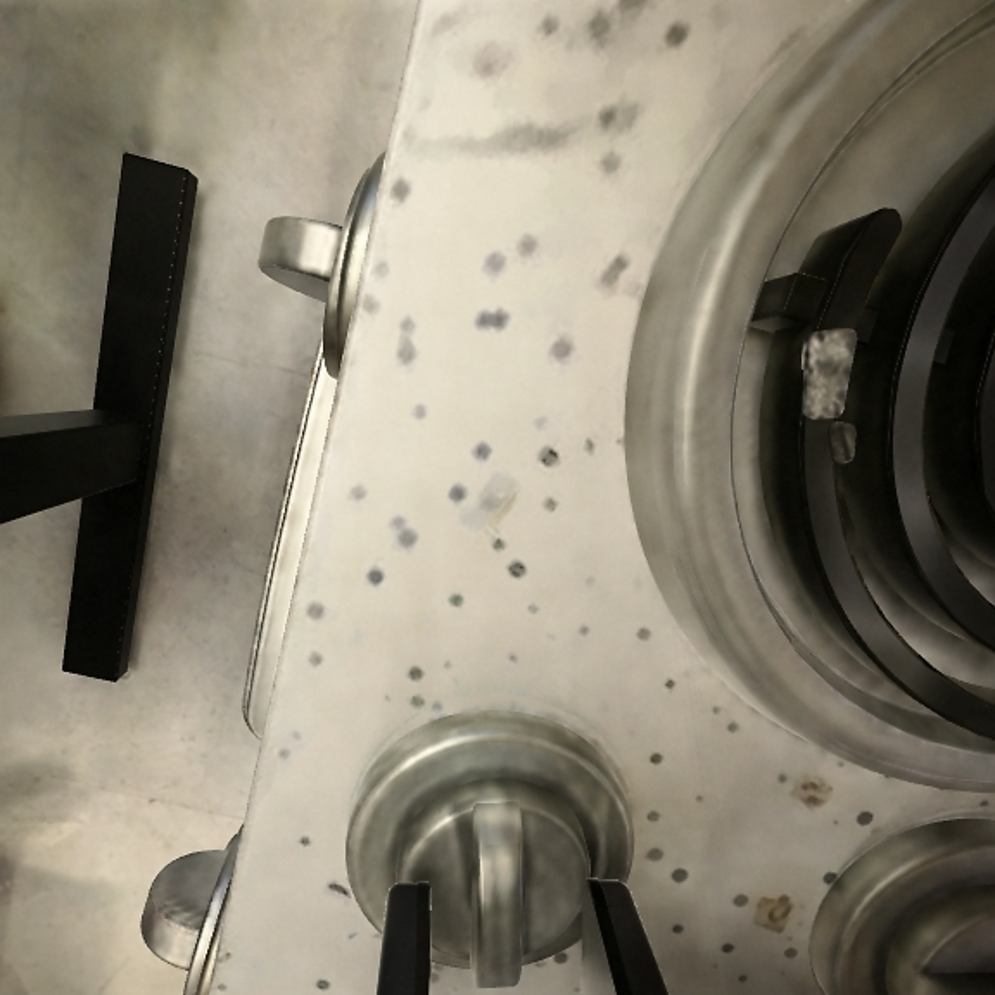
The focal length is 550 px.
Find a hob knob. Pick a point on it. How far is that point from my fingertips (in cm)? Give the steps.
Where the fingertips would meet: at (504, 931), depth ≈ 8.9 cm
Hob knob: at (519, 843), depth ≈ 8.6 cm
Ahead = object depth - fingertip depth = 8.6 - 8.9 = -0.3 cm
Right of the fingertips ≈ 0.2 cm
Down from the fingertips ≈ -1.7 cm
Total distance = √(ahead² + right² + down²) = √((-0.3)² + 0.2² + (-1.7)²) = 1.7 cm
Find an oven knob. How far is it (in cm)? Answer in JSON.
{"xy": [190, 911], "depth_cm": 15.8}
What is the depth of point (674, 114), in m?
0.081
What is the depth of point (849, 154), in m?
0.076
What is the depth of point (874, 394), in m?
0.073
